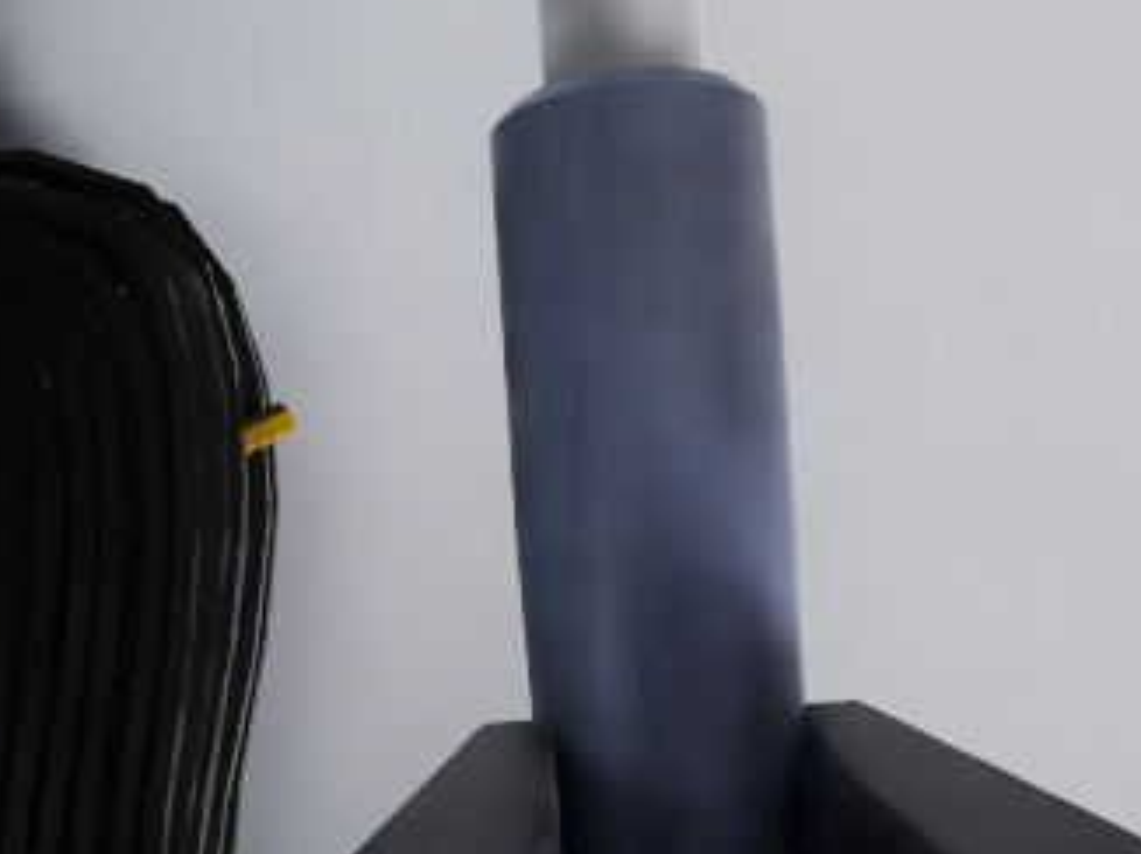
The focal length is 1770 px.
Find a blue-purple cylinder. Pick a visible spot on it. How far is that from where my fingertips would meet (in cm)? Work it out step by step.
Where the fingertips would meet: pixel (645, 796), depth: about 11.0 cm
Blue-purple cylinder: pixel (687, 194), depth: about 9.9 cm
Forward = object depth - fingertip depth = 9.9 - 11.0 = -1.1 cm
Right of the fingertips: about 0.1 cm
Down from the fingertips: about -3.5 cm
Total distance = sqrt(forward^2 + right^2 + down^2) = sqrt((-1.1)^2 + 0.1^2 + (-3.5)^2) = 3.7 cm
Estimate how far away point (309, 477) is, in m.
0.176
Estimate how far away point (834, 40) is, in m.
0.176
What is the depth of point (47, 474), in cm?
14.3
